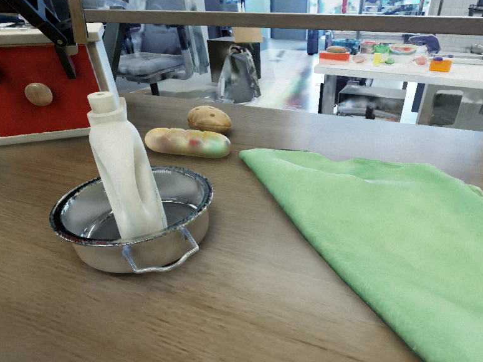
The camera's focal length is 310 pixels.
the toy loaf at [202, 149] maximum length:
3.8 inches.
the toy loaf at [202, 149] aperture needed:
1.1 inches.
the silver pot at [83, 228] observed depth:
8.7 inches.
